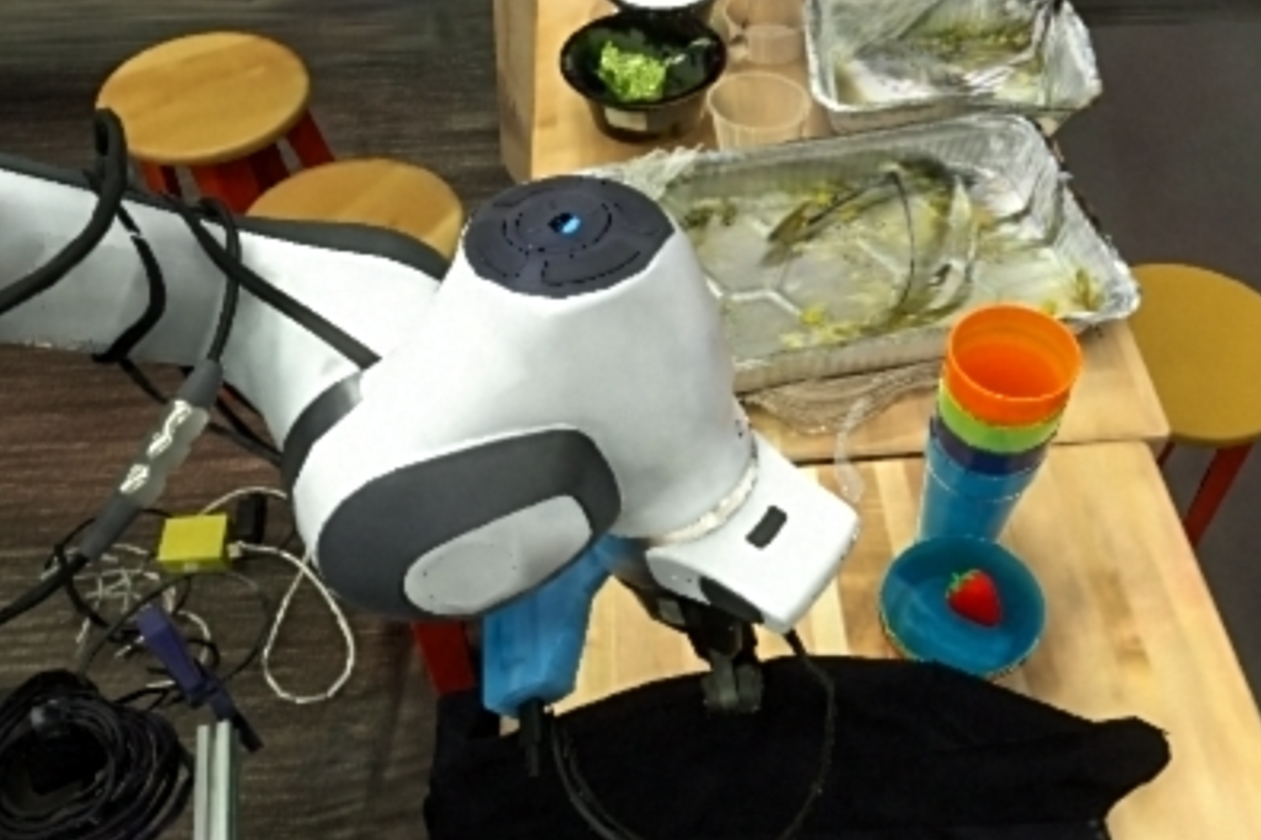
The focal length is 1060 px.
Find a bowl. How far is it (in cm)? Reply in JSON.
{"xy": [934, 634], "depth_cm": 83.0}
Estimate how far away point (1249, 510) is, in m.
2.16
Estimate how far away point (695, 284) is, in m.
0.38
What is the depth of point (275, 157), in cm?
198.8
